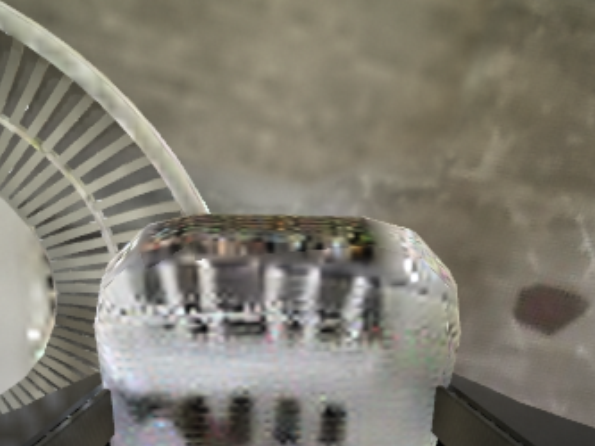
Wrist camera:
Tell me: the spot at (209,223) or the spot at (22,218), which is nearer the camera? the spot at (209,223)
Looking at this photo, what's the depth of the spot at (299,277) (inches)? 4.9 inches
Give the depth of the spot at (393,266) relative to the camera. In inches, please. 4.9 inches
